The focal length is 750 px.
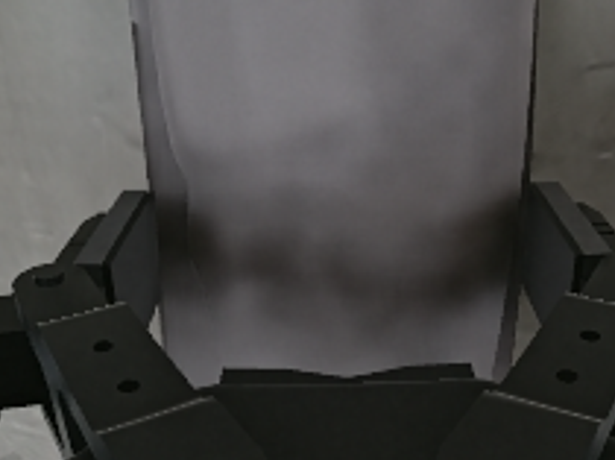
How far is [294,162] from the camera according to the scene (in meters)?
0.136

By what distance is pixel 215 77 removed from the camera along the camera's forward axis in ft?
0.431

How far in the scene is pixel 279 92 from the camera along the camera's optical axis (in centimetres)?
12.9

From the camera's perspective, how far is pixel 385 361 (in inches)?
5.93

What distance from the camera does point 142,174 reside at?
0.665ft

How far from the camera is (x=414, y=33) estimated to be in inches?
4.89

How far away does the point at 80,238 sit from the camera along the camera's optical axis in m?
0.136

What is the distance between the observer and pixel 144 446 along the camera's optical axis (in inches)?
2.56

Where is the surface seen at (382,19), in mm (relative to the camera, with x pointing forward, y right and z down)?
(125, 13, -36)

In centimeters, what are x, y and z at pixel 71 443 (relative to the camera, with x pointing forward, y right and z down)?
(9.3, -3.1, 2.9)
